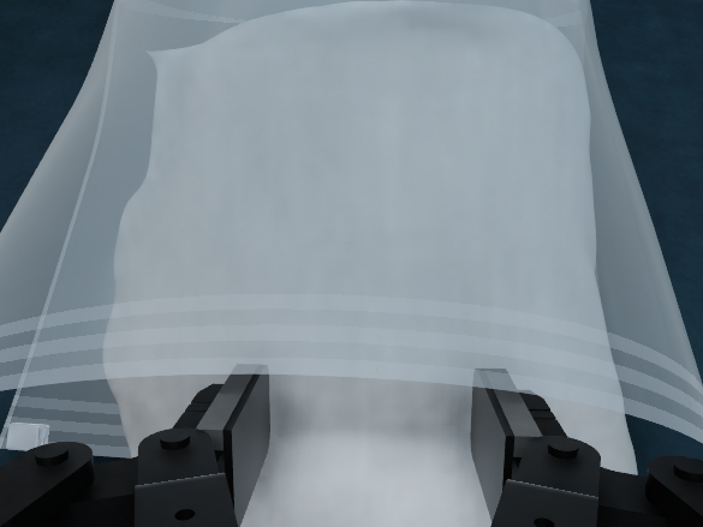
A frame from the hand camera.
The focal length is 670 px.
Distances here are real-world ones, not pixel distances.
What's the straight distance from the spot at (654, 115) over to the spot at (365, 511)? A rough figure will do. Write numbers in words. Twenty-seven centimetres
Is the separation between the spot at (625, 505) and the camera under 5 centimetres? Nope
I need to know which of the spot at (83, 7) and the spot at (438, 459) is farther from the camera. The spot at (83, 7)
